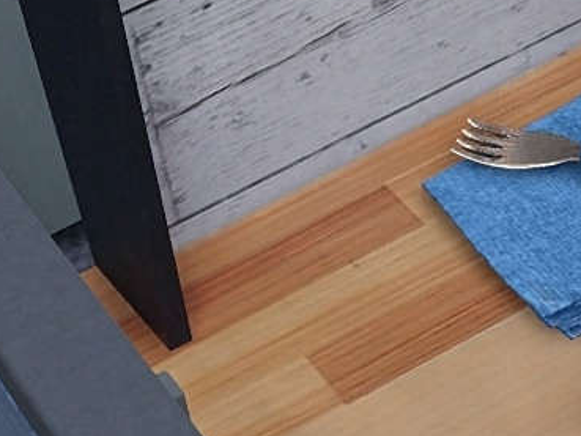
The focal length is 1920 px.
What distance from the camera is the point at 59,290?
1.286 ft

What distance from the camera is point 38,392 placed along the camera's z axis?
1.221 feet

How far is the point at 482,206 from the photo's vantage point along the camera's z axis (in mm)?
769

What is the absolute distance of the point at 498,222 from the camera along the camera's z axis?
2.497 feet

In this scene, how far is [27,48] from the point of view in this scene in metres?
1.40

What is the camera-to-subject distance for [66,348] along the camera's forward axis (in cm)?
38.0
